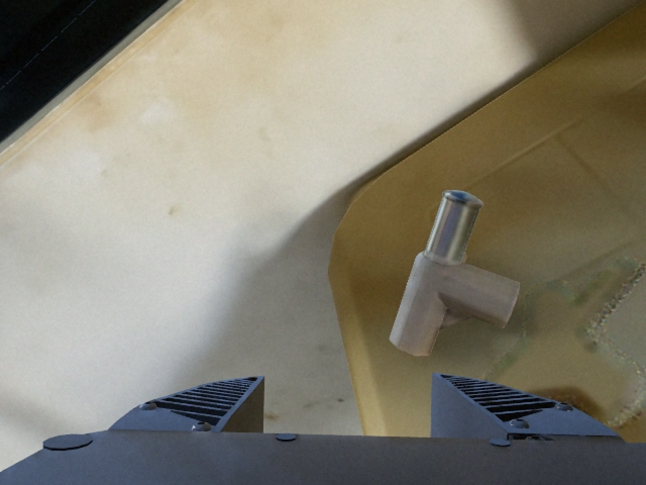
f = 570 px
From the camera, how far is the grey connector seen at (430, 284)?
About 315 millimetres.
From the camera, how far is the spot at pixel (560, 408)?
About 129 millimetres.
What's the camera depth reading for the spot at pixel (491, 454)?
About 61 millimetres.
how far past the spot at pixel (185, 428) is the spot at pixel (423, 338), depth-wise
About 211 millimetres.
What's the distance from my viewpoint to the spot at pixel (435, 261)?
About 316 millimetres.
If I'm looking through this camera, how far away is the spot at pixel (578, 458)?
About 61 millimetres.
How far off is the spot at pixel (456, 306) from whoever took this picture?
About 316 millimetres.
